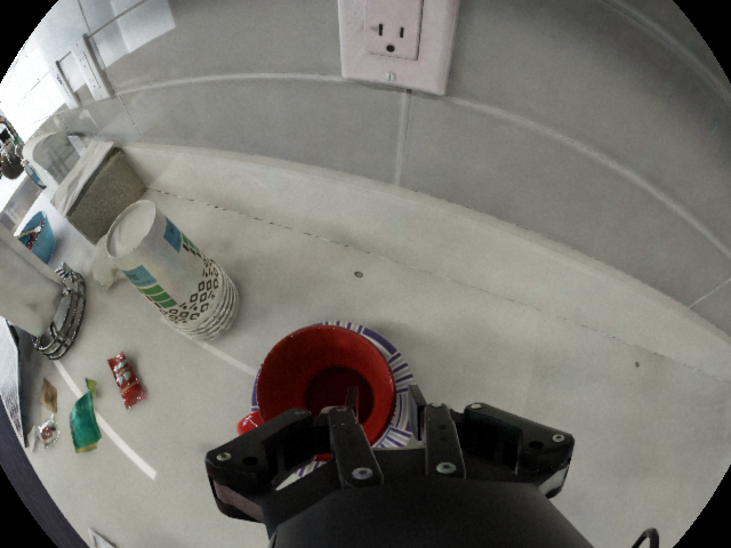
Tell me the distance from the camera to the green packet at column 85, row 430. That's 20.3cm.
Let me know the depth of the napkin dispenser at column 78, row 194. Maybe 27.2cm.
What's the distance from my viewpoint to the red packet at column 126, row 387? Looks like 24.1cm.
